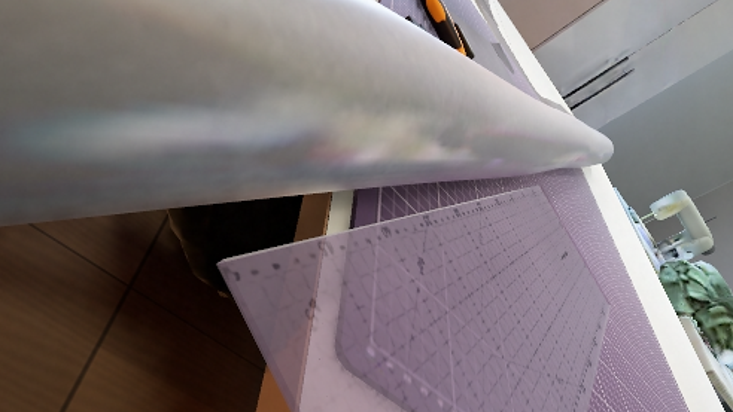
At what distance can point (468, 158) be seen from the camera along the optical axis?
0.238 metres

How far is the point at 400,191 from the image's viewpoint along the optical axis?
0.898 feet

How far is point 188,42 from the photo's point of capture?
8.4cm

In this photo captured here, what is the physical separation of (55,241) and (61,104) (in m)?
1.140

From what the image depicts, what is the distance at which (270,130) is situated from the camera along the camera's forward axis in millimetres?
108

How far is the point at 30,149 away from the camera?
0.231 feet

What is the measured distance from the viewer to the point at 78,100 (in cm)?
7.2

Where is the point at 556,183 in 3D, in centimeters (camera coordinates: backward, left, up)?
(-70.2, -25.0, 2.9)

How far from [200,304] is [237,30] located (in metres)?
1.240

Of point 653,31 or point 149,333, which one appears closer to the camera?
point 149,333

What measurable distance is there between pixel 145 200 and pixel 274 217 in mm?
1012

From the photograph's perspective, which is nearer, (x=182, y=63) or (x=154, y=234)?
(x=182, y=63)

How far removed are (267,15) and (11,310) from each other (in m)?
1.036

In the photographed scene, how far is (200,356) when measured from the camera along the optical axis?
1178 mm

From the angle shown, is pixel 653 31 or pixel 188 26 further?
pixel 653 31

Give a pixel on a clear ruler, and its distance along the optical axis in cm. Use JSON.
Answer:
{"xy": [401, 339], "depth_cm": 19.9}

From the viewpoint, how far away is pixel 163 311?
1.166m

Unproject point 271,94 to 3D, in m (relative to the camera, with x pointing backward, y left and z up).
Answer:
(-0.104, 0.018, 0.021)
